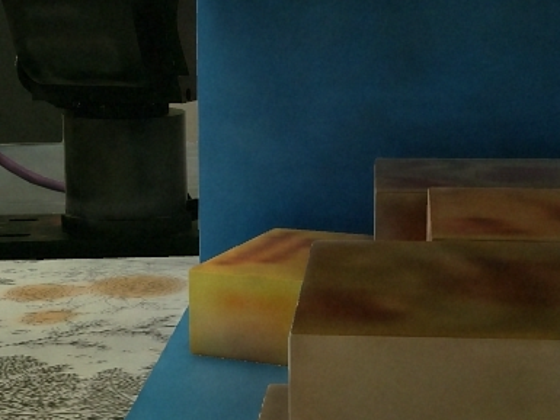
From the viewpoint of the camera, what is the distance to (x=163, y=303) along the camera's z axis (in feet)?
1.458

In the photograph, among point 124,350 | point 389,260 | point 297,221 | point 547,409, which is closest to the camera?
point 547,409

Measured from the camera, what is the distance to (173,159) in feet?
1.813

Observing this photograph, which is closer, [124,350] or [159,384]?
[159,384]

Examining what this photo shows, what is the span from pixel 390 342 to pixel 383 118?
245 mm

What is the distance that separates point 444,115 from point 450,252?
189 mm

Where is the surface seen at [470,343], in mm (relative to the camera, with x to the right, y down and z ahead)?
(27, 19, 162)

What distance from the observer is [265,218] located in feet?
1.349

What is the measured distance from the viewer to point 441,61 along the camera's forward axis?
15.61 inches

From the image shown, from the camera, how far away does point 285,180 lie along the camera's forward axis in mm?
408

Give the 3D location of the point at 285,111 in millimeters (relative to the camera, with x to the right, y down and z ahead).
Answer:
(2, -36, 403)

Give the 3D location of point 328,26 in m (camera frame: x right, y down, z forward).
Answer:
(0.017, -0.065, 0.397)

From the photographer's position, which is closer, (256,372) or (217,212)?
(256,372)

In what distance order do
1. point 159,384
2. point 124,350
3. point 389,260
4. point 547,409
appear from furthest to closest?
point 124,350
point 159,384
point 389,260
point 547,409

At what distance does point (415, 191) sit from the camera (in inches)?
11.97

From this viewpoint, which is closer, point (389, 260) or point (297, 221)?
point (389, 260)

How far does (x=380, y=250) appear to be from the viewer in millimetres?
218

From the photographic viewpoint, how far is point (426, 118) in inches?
15.76

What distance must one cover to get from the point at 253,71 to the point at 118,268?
0.142 meters

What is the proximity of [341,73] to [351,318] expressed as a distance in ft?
0.782

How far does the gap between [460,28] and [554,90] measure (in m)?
0.040

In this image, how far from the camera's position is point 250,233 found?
1.353 feet

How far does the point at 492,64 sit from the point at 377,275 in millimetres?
215
